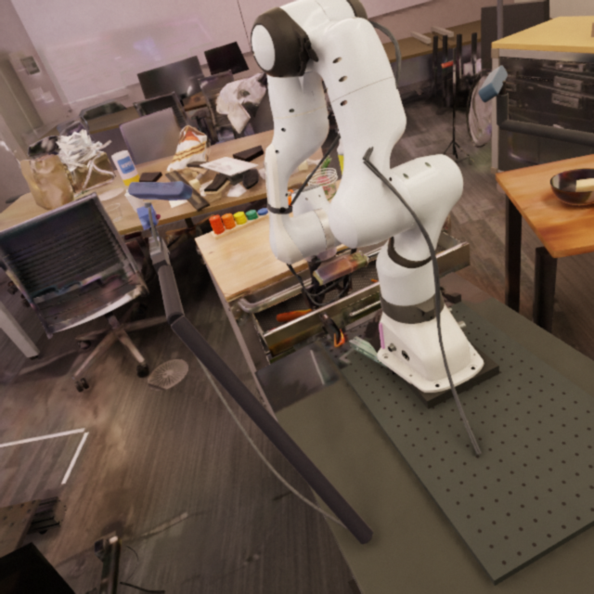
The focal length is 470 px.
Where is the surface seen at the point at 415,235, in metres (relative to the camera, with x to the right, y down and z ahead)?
(0.213, -0.111, 0.843)

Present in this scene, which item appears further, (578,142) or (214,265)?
(214,265)

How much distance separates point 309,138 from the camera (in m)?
0.92

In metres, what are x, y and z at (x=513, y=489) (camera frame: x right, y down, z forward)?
(0.335, 0.298, 0.725)

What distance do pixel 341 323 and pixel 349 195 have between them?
1.753ft

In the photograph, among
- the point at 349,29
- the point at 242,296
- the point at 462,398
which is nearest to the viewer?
the point at 349,29

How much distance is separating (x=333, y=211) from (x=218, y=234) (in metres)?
0.84

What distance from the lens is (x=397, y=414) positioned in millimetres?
900

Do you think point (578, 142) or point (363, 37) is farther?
point (578, 142)

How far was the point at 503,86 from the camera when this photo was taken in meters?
1.05

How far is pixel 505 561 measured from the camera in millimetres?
650

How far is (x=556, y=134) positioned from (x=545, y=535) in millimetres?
774

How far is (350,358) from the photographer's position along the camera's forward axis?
1.06 metres

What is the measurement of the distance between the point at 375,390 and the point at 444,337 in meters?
0.18

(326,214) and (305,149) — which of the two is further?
(326,214)

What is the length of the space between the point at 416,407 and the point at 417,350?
0.368 feet

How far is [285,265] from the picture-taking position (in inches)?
51.35

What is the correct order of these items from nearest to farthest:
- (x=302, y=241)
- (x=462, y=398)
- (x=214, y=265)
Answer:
1. (x=462, y=398)
2. (x=302, y=241)
3. (x=214, y=265)

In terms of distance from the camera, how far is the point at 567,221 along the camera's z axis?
1400 millimetres

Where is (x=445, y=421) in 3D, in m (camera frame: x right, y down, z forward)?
(0.272, 0.228, 0.857)

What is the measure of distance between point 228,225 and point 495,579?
1.22m

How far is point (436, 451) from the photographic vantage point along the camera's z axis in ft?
2.67

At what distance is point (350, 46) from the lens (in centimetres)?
71.6
